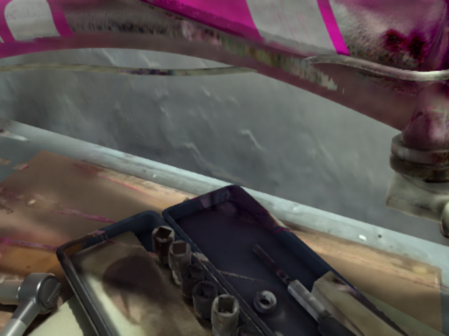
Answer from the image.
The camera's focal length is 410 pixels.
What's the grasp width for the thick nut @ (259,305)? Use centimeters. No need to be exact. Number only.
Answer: 2
